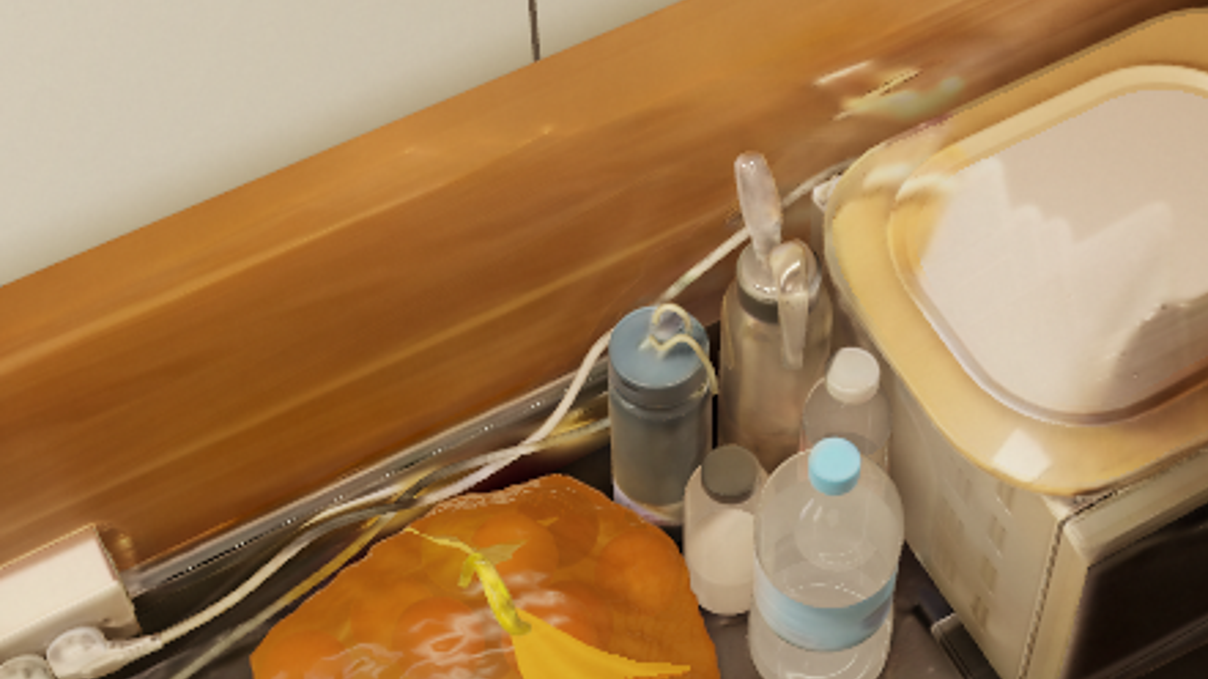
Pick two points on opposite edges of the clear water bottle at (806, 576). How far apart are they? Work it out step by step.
True span: about 8.7 cm
Opposite edges: (753, 573), (895, 581)
Apparent span = sqrt((895 - 753)^2 + (581 - 573)^2) = 142 px
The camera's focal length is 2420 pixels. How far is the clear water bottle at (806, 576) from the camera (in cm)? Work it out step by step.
Depth = focal length * true span / apparent span = 2420 * 8.7 / 142 = 148.3 cm
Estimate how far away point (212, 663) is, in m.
1.562
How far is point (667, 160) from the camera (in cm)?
150.5
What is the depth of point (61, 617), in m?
1.409
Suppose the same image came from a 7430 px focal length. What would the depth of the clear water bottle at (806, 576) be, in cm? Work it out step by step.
Depth = focal length * true span / apparent span = 7430 * 8.7 / 142 = 455.2 cm
